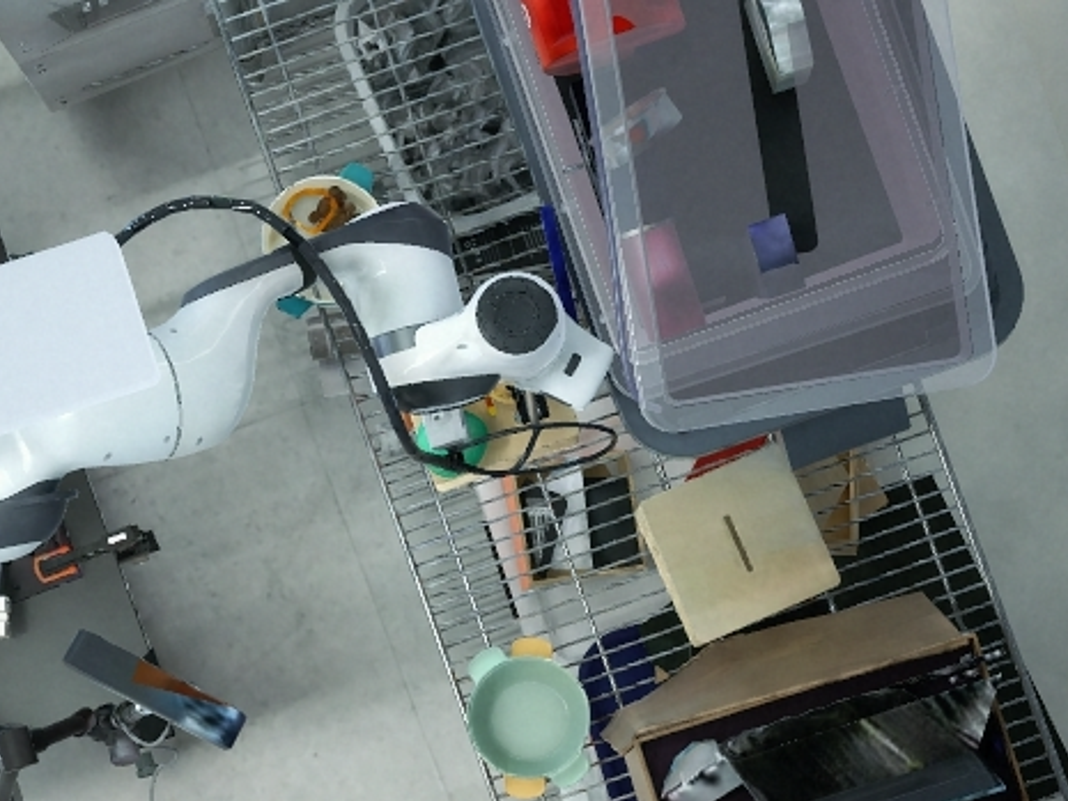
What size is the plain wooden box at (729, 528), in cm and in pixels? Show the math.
Physical size ≈ 15.0 cm
Opposite edges: (705, 473), (768, 617)
Size in the image = √((768 − 705)² + (617 − 473)²) = 157 px
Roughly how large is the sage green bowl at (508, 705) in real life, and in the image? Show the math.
Physical size ≈ 11.9 cm
Opposite edges: (466, 714), (589, 721)
Size in the image = √((589 − 466)² + (721 − 714)²) = 123 px
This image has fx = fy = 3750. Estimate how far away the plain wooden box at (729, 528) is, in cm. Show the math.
Depth = focal length × physical size / size in the image = 3750 × 15.0 / 157 = 358.3 cm
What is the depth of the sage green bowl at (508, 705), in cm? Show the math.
Depth = focal length × physical size / size in the image = 3750 × 11.9 / 123 = 362.8 cm
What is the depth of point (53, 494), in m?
3.14
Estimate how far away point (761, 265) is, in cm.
336.9
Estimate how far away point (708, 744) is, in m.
3.47
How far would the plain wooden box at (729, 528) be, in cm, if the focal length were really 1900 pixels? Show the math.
Depth = focal length × physical size / size in the image = 1900 × 15.0 / 157 = 181.5 cm
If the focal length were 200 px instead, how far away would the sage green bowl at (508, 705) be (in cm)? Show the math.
Depth = focal length × physical size / size in the image = 200 × 11.9 / 123 = 19.3 cm
